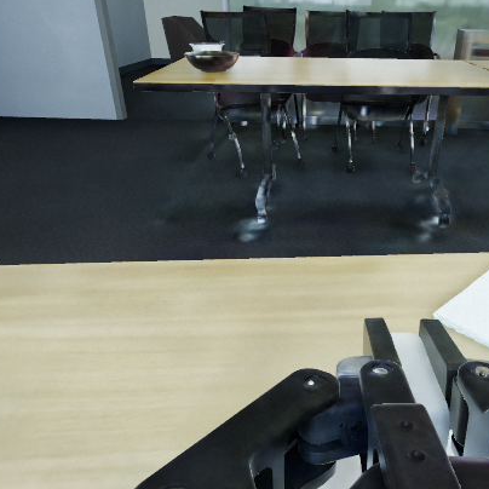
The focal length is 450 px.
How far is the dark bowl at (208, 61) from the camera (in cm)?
162.2
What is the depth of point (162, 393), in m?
0.316
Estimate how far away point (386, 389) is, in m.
0.113
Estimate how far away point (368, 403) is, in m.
0.107
